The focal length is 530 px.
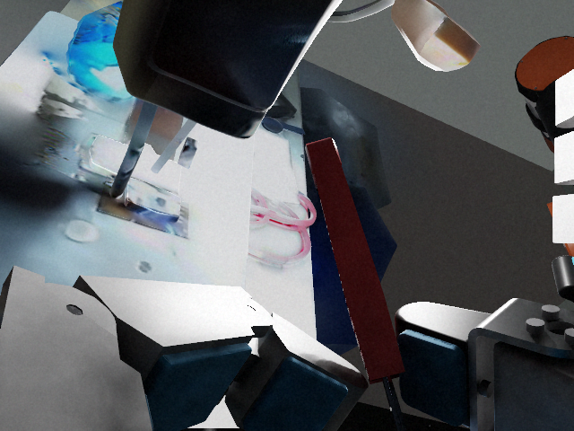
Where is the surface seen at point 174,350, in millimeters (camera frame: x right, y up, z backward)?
(-21, -25, -98)

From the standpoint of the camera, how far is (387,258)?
1.223 m

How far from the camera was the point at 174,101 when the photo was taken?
0.808ft

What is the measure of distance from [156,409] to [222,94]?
6.33 inches

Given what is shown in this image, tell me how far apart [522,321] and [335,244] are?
0.161 ft

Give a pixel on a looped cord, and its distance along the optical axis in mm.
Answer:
(308, 245), 520 mm

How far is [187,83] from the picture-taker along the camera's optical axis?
23.6cm

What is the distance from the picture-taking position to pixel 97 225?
30.0cm

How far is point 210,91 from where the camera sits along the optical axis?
0.768 feet

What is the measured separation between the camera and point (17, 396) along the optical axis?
0.063m

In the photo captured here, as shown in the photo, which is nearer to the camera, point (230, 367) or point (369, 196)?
point (230, 367)

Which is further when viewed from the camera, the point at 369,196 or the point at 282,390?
the point at 369,196

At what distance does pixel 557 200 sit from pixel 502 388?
0.180 metres

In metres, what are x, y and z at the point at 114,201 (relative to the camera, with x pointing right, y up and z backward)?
(-0.104, 0.008, -0.318)

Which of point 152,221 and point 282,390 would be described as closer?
point 282,390

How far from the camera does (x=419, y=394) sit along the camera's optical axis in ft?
0.446

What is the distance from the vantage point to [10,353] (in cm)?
6.9

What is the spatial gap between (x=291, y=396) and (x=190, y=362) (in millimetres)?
40
